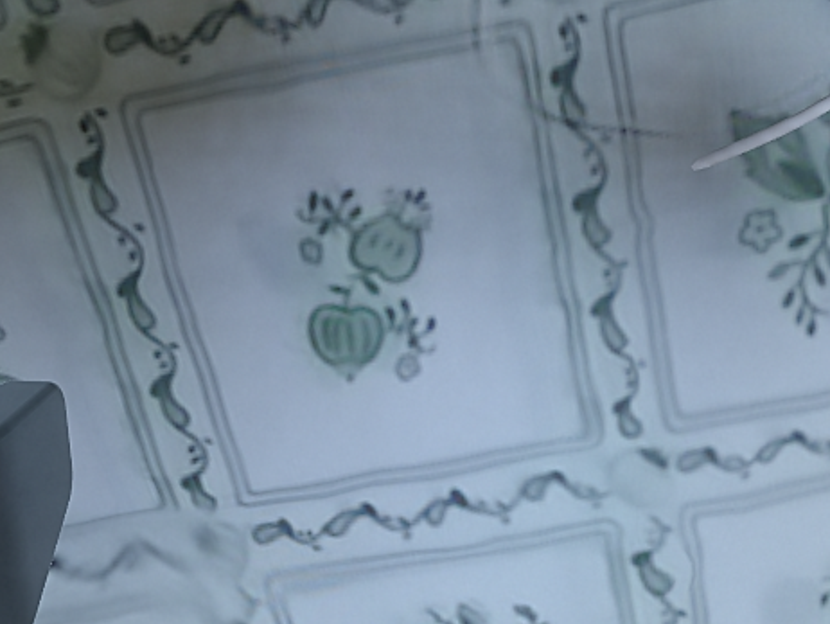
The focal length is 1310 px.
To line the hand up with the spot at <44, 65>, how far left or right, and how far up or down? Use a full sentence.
Lining the jaws up with the spot at <44, 65> requires a translation of 8.4 centimetres to the left and 0.5 centimetres up.
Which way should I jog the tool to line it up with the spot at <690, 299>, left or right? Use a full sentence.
The lateral correction needed for the spot at <690, 299> is to the right.
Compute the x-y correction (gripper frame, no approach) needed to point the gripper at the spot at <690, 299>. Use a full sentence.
The gripper should go 3.3 centimetres to the right and 3.9 centimetres down.
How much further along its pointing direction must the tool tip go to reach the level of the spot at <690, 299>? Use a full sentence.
The forward distance from the fingertips along the tool axis to the spot at <690, 299> is 13.3 centimetres.
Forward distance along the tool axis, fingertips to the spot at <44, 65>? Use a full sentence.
The forward offset of the spot at <44, 65> from the gripper's fingertips along the gripper's pointing direction is 13.5 centimetres.
